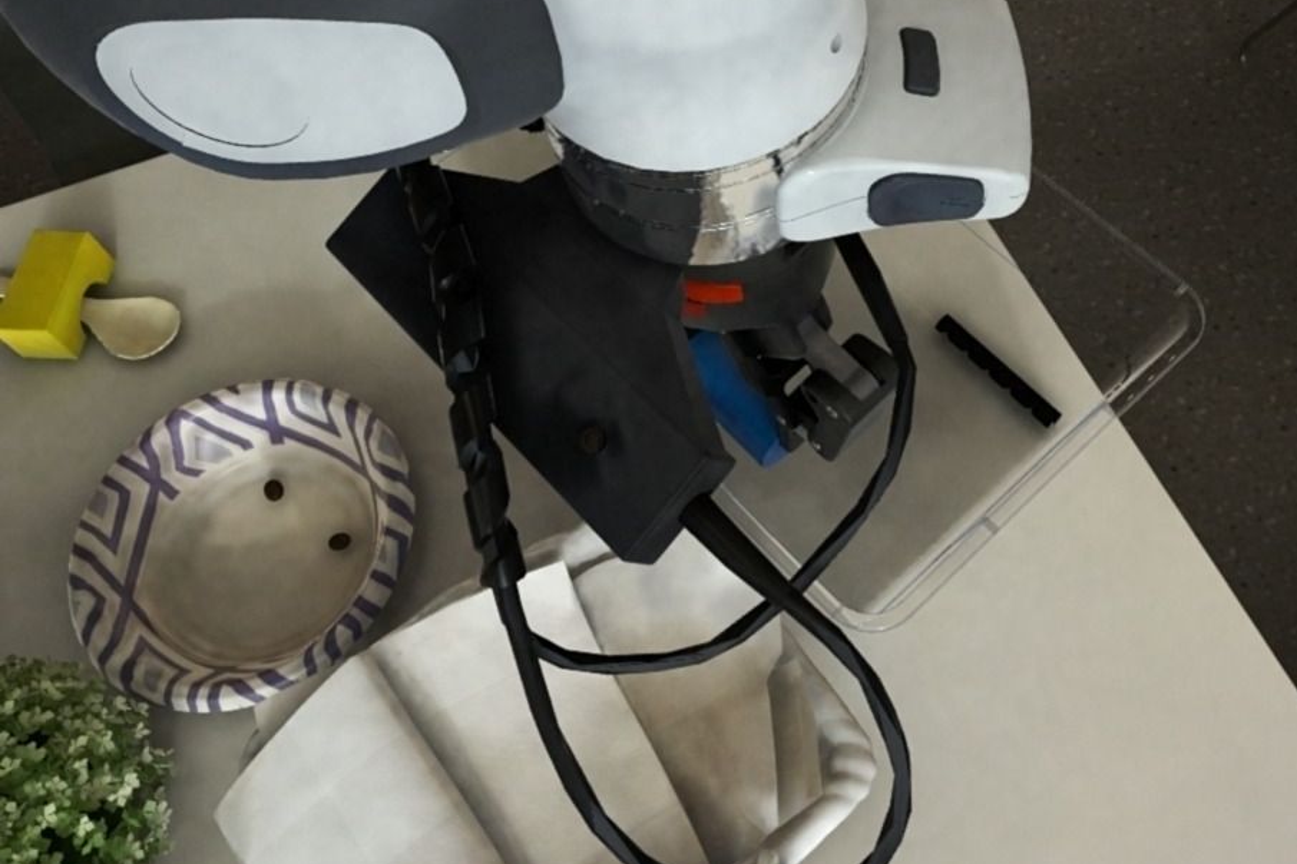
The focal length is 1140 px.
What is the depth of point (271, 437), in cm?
54.8
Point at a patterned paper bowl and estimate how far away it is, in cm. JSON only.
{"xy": [142, 583], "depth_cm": 51.6}
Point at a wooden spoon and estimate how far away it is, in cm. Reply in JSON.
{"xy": [132, 331], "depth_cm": 59.5}
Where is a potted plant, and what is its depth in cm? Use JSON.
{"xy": [53, 848], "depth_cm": 38.8}
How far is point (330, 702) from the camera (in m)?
0.392
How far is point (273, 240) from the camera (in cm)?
62.4
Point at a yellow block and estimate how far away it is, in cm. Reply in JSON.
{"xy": [30, 324], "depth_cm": 56.7}
